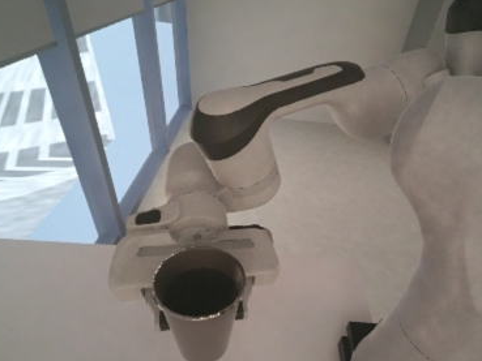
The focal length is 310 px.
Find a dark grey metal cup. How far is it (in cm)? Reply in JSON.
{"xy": [197, 321], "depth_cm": 27.6}
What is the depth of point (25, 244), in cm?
60.1
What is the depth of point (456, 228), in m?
0.233
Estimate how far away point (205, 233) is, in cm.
39.3
